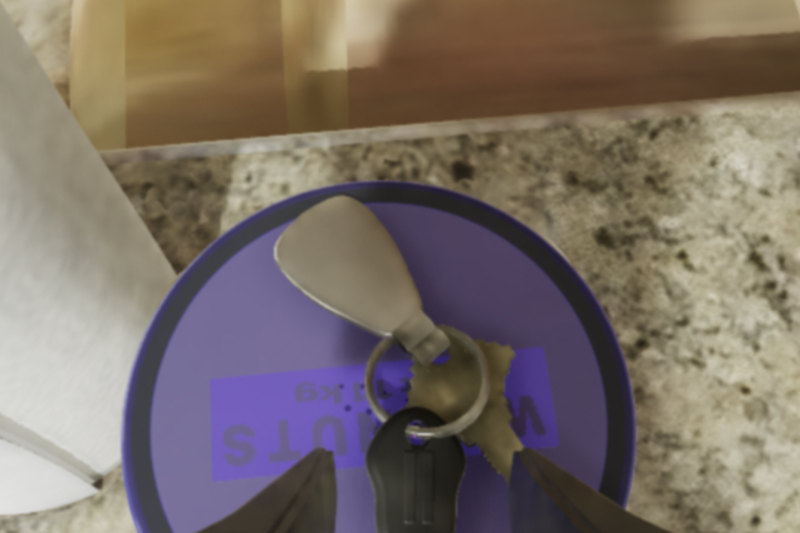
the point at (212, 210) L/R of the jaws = left
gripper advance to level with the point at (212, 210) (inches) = 9.5
